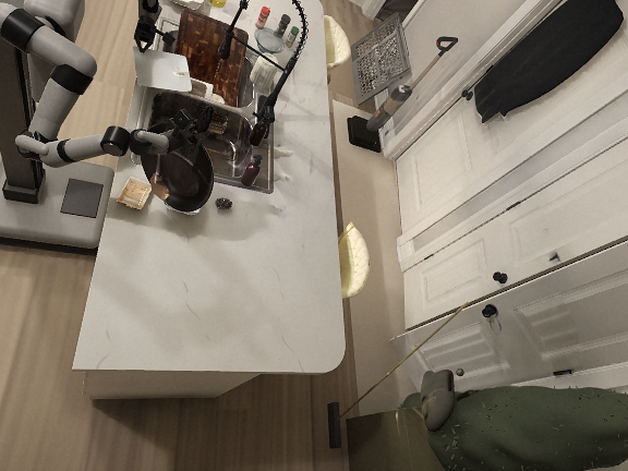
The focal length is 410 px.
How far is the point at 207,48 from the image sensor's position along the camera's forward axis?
197.2cm

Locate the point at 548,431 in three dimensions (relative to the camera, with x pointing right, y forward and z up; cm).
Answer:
(88.3, 148.2, -73.4)

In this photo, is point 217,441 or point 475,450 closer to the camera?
point 475,450

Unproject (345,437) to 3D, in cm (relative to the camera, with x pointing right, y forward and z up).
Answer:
(18.6, 237.6, -117.3)

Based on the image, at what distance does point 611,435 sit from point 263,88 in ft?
6.580

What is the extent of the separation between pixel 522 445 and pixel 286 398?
124.8cm

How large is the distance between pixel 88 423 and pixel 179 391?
0.408 meters

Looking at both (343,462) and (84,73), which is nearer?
(84,73)

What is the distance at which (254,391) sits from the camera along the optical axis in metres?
2.272

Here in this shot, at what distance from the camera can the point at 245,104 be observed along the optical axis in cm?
206.5

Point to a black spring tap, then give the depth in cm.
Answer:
(224,52), 171.0 cm

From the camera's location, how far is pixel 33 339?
1957 millimetres

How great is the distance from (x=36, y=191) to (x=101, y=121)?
0.786 meters

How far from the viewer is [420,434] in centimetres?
195.3

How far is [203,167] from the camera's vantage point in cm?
139.8

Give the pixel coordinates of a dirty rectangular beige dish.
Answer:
[136,193]

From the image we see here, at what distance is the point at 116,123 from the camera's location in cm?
262.2

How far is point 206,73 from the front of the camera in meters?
1.978

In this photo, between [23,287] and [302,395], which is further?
[302,395]
